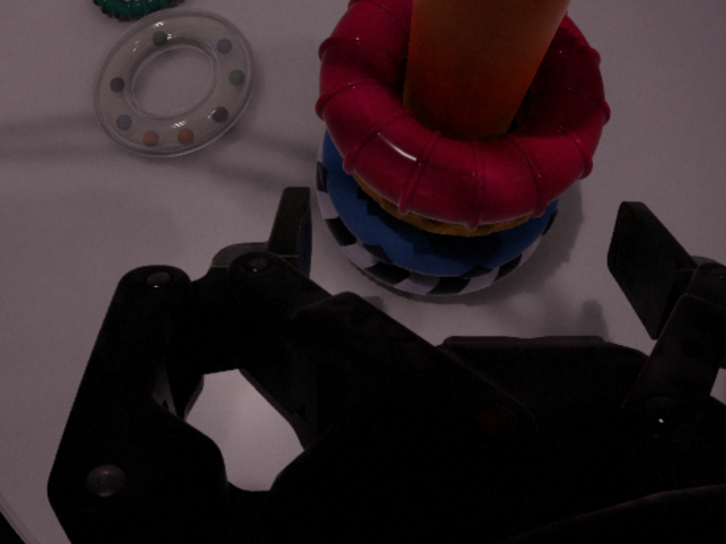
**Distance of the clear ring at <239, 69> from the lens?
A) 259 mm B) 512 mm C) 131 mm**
A

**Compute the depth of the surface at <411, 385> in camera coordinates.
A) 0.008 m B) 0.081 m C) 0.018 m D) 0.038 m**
B

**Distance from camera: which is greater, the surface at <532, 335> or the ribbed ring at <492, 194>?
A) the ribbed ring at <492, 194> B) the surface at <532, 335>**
B

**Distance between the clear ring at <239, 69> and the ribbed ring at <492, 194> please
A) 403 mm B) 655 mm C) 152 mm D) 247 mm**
C

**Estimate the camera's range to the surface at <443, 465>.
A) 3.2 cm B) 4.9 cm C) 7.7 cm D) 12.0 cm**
C

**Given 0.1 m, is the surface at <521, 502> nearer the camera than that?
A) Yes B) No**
A

